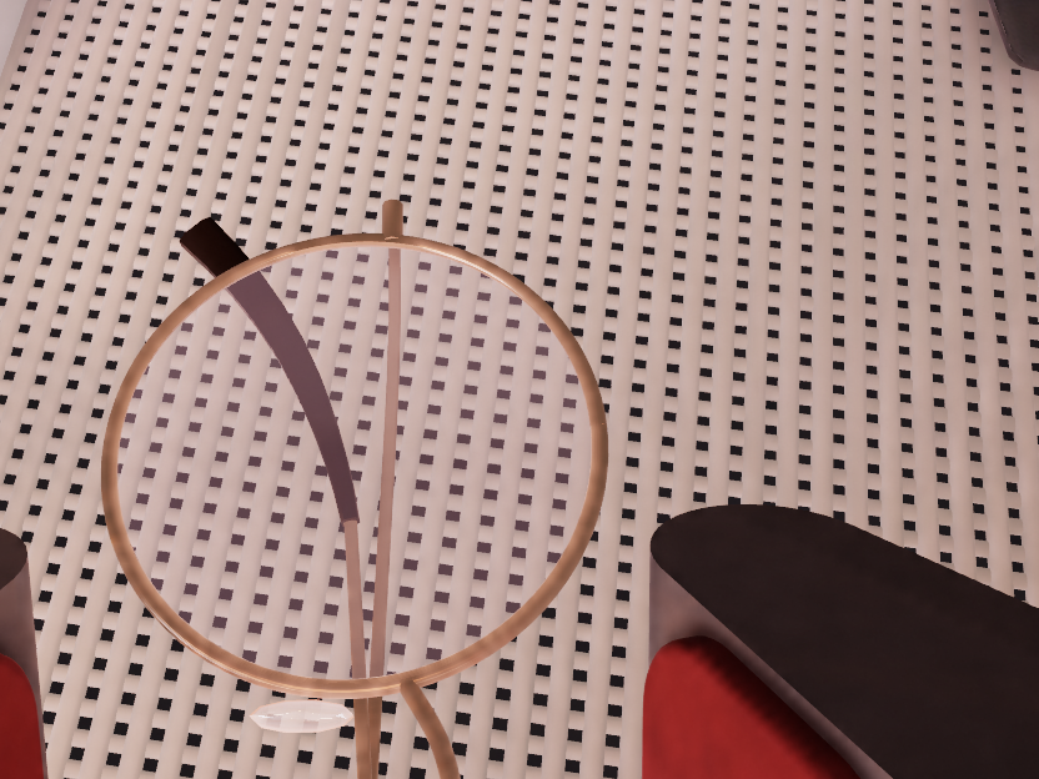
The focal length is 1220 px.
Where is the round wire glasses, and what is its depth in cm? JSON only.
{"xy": [265, 448], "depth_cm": 12.0}
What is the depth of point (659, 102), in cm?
21.8
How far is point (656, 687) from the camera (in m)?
0.09
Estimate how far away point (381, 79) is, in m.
0.22
